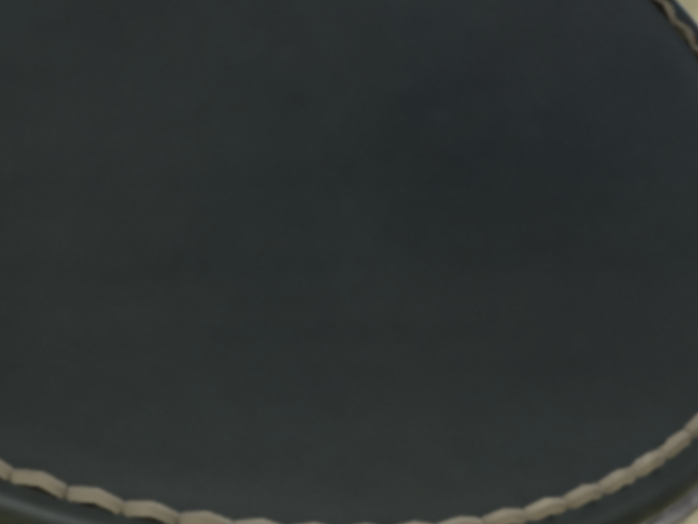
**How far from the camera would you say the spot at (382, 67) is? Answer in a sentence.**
The depth is 19.4 cm.

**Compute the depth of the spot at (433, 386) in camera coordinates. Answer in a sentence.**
The spot at (433, 386) sits about 16.8 cm away.

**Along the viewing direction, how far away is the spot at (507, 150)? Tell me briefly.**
Maybe 19.1 cm.

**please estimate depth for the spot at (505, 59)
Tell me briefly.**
Looks like 20.1 cm.

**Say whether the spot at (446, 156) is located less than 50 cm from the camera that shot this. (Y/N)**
Y

